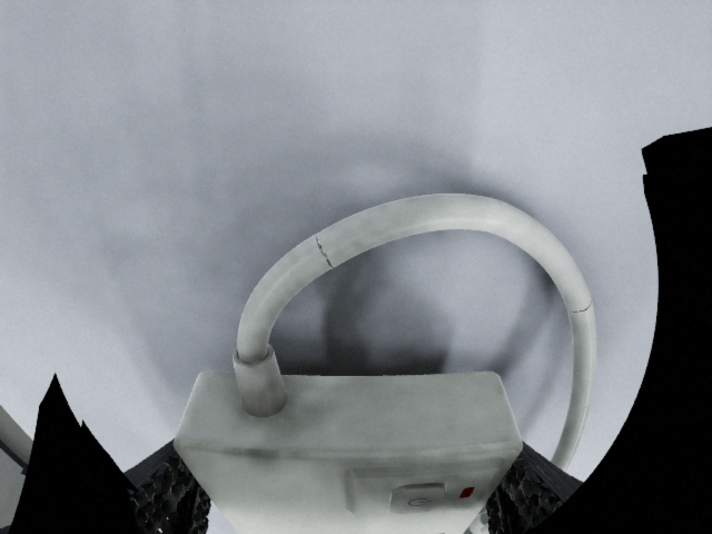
<question>Say the depth of the white power strip at x=359, y=446. Answer in a sentence.</question>
<answer>Along the camera's viewing axis, the white power strip at x=359, y=446 is 7.5cm out.</answer>
<question>Of point x=132, y=407 and point x=575, y=164, which sits deeper in the scene? Answer in a sentence.</question>
<answer>Ranking point x=132, y=407 and point x=575, y=164 by depth, the farther comes out as point x=132, y=407.</answer>
<question>Let me know the depth of point x=424, y=51. Answer in a sentence.</question>
<answer>By my estimate, point x=424, y=51 is 6.3cm from the camera.</answer>
<question>What's the depth to the white power cord at x=554, y=260? Answer in a sentence.</question>
<answer>From where the picture was taken, the white power cord at x=554, y=260 is about 7.4cm away.</answer>
